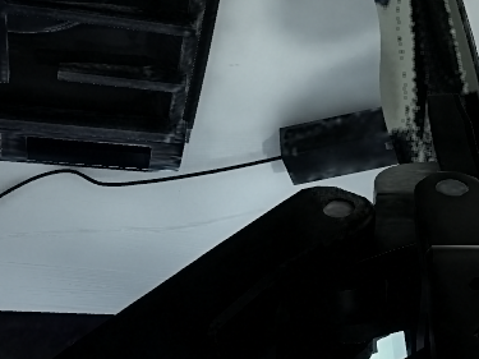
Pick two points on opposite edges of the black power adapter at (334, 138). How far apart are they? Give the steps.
Physical span ≈ 5.3 cm
Edges: (330, 117), (342, 174)
Span in pixels = √((342 − 330)² + (174 − 117)²) = 58 px
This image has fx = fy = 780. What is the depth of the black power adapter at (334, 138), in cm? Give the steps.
Distance from the camera = focal length × physical span / span in pixels = 780 × 5.3 / 58 = 71.3 cm
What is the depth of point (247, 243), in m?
0.109
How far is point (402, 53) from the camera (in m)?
0.203
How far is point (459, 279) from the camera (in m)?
0.096
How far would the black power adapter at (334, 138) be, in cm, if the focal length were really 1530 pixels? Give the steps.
Distance from the camera = focal length × physical span / span in pixels = 1530 × 5.3 / 58 = 139.8 cm
